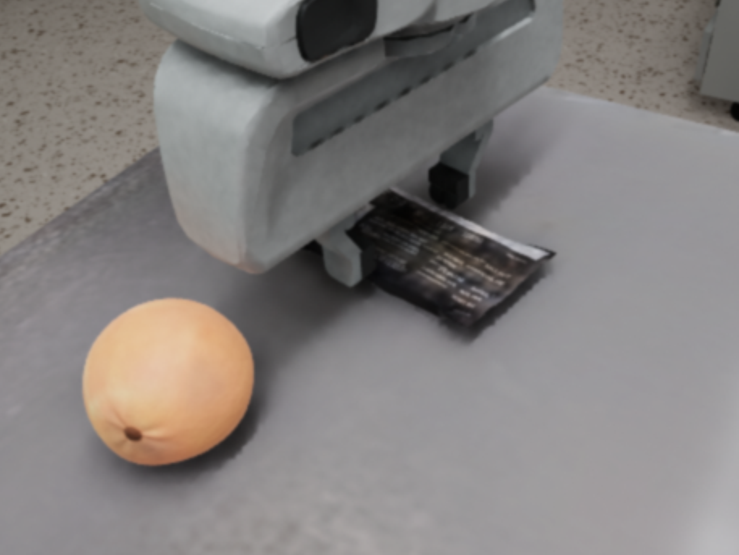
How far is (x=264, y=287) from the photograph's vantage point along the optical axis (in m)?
0.381

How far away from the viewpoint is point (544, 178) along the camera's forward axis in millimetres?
431

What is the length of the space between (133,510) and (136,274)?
0.131 meters

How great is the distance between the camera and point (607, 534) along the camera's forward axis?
10.68 inches

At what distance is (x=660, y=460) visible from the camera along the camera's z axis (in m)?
0.292

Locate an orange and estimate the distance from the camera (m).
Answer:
[133, 376], 0.277 m

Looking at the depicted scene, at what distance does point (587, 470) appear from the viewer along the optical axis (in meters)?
0.291

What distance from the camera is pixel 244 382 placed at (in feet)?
0.970

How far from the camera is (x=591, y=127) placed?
46.7cm

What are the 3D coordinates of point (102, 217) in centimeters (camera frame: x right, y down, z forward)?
(-13.3, -3.0, 43.0)

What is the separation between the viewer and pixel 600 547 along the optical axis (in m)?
0.268

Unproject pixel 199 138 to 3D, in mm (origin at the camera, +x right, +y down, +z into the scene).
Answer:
(-52, -44, 264)
